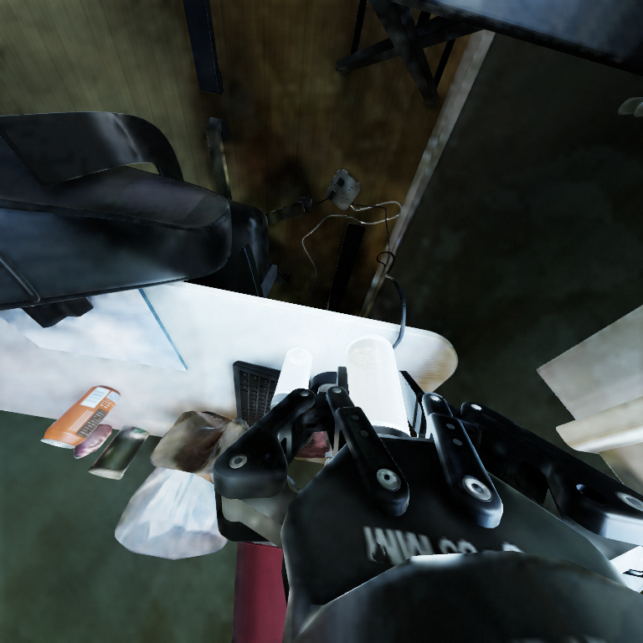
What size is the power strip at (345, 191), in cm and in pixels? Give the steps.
Actual span ≈ 10.4 cm
Endpoints: (331, 181), (354, 198)
Span in the image = sqrt((354 - 331)^2 + (198 - 181)^2) = 29 px
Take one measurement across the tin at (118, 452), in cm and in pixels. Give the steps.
Actual span ≈ 9.1 cm
Endpoints: (108, 444), (130, 462)
Span in the image = sqrt((130 - 108)^2 + (462 - 444)^2) = 28 px
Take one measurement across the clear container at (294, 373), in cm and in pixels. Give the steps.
Actual span ≈ 4.2 cm
Endpoints: (281, 369), (309, 378)
Span in the image = sqrt((309 - 281)^2 + (378 - 369)^2) = 29 px
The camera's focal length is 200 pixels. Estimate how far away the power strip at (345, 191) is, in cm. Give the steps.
Distance from the camera = focal length * actual span / span in the image = 200 * 10.4 / 29 = 71.7 cm
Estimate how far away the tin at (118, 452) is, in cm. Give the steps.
Distance from the camera = focal length * actual span / span in the image = 200 * 9.1 / 28 = 65.0 cm
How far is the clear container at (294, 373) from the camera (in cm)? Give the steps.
Distance from the camera = focal length * actual span / span in the image = 200 * 4.2 / 29 = 29.0 cm
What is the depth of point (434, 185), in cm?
61.8
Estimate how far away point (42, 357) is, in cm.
41.9
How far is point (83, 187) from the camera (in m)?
0.335
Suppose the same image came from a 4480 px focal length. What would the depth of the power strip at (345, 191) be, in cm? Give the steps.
Distance from the camera = focal length * actual span / span in the image = 4480 * 10.4 / 29 = 1606.6 cm
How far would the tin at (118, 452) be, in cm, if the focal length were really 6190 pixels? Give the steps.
Distance from the camera = focal length * actual span / span in the image = 6190 * 9.1 / 28 = 2011.8 cm
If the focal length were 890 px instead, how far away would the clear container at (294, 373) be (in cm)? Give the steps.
Distance from the camera = focal length * actual span / span in the image = 890 * 4.2 / 29 = 128.9 cm
